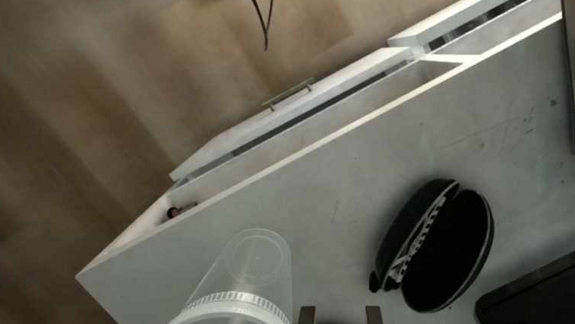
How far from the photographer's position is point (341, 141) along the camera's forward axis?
1.129 feet

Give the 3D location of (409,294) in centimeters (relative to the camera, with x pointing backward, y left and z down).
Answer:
(-37.7, -15.9, 16.4)

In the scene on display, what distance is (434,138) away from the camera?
331 mm

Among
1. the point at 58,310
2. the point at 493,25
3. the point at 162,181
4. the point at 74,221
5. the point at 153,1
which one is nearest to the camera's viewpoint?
the point at 493,25

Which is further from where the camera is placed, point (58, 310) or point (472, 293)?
point (58, 310)

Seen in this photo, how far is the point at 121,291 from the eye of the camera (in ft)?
1.447

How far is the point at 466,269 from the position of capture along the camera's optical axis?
0.331 metres

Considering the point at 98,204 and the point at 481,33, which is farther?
the point at 98,204

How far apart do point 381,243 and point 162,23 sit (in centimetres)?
86.7

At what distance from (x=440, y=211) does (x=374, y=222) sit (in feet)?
0.267

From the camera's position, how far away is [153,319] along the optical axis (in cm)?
45.3

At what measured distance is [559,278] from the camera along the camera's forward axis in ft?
1.037

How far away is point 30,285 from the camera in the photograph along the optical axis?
4.121 feet

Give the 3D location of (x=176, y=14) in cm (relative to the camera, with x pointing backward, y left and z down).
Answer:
(-89.0, 29.3, -42.1)

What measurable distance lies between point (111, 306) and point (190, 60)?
0.681 m

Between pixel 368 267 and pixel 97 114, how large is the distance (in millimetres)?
943

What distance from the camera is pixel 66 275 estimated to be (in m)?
1.231

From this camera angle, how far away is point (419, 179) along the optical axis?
351mm

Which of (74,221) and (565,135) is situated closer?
(565,135)

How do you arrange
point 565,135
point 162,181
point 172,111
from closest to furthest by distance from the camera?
point 565,135 → point 172,111 → point 162,181

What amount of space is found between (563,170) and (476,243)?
152 millimetres

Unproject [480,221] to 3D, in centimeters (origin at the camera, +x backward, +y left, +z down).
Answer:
(-32.8, -23.1, 7.0)

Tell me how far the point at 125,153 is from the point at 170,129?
160mm
